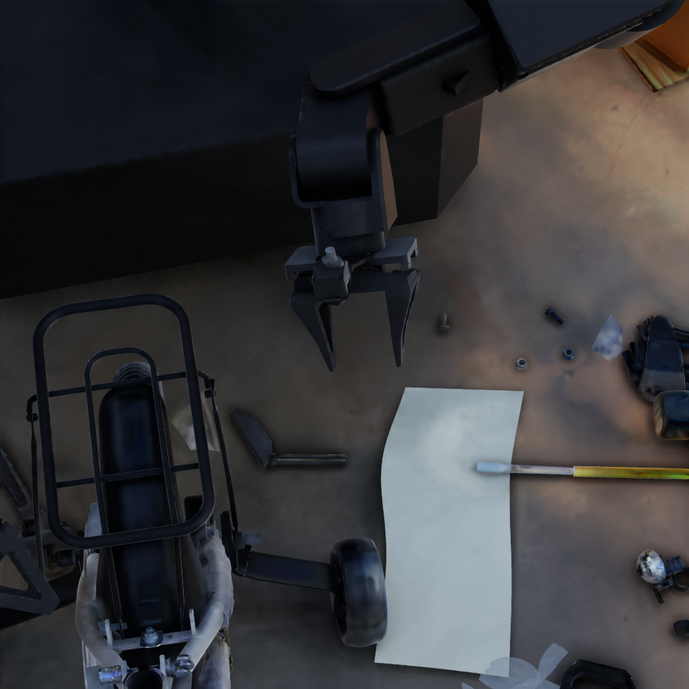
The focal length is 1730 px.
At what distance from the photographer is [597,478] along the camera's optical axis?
1802mm

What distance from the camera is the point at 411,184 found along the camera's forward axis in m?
1.839

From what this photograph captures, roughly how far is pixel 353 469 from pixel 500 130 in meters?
0.466

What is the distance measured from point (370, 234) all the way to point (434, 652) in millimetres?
492

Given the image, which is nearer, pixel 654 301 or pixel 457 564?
pixel 457 564

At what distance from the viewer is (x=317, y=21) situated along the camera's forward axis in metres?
1.777

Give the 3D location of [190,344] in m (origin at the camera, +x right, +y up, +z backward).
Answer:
(-0.129, 0.000, -1.455)

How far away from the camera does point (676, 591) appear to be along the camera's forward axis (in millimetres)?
1740

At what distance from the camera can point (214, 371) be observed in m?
1.868

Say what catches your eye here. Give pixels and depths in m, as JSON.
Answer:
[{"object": "translucent plastic scrap", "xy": [604, 344], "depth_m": 1.870}, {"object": "white paper sheet", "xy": [468, 533], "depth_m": 1.761}, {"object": "translucent white bow", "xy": [511, 669], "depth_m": 1.686}]

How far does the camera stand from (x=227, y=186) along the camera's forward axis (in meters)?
1.770

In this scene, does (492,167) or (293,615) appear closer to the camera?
(293,615)

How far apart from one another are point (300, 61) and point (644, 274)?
463 millimetres

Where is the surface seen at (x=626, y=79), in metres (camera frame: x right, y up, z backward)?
(0.334, 0.314, -2.053)

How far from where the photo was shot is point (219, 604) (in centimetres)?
143.5

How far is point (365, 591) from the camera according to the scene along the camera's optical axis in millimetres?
1638

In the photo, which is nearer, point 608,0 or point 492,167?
point 608,0

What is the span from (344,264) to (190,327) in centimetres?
18.6
